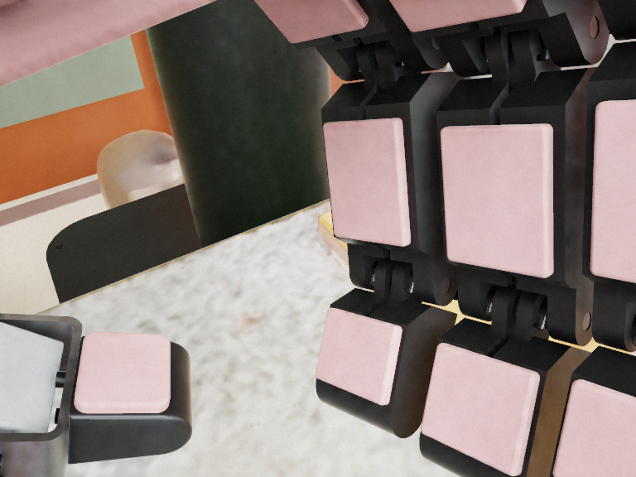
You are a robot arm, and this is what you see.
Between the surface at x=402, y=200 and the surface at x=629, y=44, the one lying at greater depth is the surface at x=402, y=200.
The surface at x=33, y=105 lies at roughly 1563 millimetres from the camera.
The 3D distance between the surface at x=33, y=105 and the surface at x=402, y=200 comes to 1679 millimetres.
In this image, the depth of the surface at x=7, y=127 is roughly 1561 millimetres.
